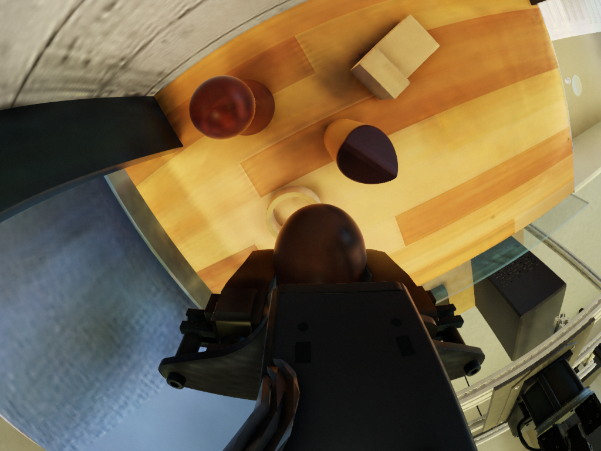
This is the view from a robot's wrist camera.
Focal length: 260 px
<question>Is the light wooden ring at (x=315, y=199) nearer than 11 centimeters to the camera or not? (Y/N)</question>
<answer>N</answer>
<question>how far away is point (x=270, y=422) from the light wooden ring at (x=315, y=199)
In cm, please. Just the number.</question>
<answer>15.8</answer>
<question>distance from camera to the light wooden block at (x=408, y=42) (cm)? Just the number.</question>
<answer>12.7</answer>
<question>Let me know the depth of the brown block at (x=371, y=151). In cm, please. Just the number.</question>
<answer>10.3</answer>
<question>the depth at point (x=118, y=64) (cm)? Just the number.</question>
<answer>8.6</answer>
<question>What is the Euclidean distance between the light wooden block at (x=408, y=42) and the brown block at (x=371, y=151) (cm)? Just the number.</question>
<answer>9.5</answer>
